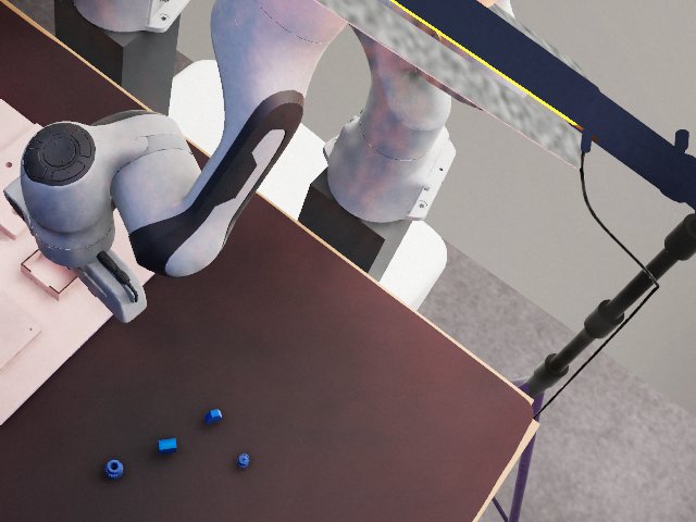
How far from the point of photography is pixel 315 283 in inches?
56.12

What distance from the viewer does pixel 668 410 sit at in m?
2.445

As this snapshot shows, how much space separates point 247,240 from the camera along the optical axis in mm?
1433

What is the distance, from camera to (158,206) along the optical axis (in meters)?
1.010

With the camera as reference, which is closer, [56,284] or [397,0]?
[397,0]

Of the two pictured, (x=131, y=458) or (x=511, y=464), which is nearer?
(x=131, y=458)

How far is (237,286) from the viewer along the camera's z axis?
4.578 ft

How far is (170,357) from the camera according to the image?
132.4cm

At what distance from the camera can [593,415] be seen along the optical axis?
239.1 cm

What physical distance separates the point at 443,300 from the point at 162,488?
1.307 meters

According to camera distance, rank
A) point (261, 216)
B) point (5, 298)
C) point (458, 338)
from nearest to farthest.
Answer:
point (5, 298) → point (261, 216) → point (458, 338)

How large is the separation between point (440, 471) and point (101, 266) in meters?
0.522

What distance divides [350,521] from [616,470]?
1.238 m

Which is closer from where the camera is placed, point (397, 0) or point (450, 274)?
point (397, 0)

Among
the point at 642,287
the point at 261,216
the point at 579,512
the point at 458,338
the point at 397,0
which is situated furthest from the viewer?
the point at 458,338

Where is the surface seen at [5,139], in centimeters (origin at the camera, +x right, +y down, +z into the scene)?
(-47.9, -17.0, 141.6)

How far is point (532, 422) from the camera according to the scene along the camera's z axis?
4.589 ft

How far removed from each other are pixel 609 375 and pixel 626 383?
0.152 ft

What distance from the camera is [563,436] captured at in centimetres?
234.8

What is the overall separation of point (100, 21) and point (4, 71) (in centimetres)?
16.7

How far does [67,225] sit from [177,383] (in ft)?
1.136

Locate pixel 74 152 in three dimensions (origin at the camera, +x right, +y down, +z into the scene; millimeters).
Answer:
(-266, -105, 982)

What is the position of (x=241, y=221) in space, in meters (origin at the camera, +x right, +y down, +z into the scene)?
(-0.152, -0.057, 1.447)
